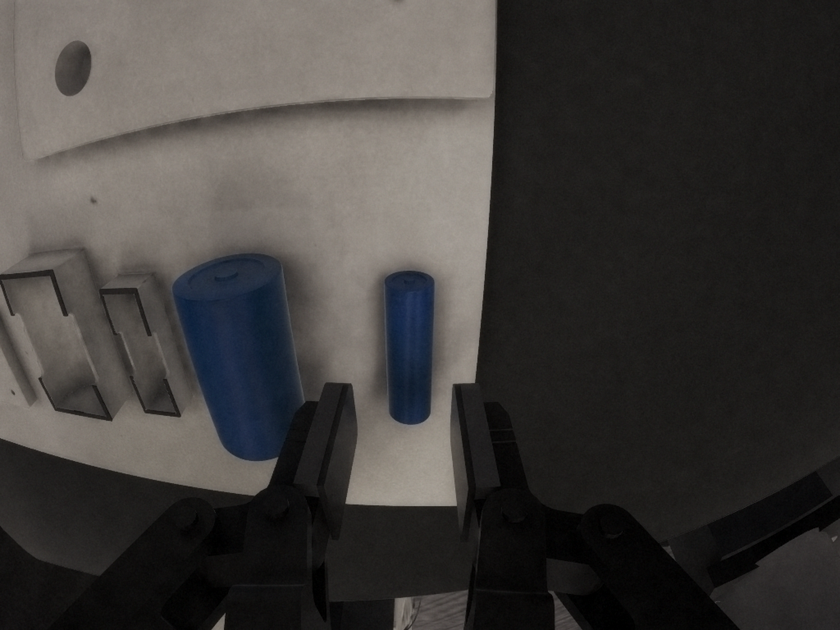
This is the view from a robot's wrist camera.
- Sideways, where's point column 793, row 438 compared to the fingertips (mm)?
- It comes to 240 millimetres right.
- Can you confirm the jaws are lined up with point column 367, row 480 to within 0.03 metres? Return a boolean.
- False
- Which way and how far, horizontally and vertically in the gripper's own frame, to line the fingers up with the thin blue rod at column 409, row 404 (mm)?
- The gripper should go 2 millimetres right and 10 millimetres down.
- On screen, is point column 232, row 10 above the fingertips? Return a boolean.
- True.
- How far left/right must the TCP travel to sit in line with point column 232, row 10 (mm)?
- Roughly 41 millimetres left.
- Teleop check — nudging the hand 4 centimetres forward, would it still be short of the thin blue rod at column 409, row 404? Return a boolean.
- False
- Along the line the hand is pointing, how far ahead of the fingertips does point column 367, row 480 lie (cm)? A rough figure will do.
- Something like 3 centimetres.
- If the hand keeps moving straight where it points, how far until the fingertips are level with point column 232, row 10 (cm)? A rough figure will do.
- Approximately 2 centimetres.
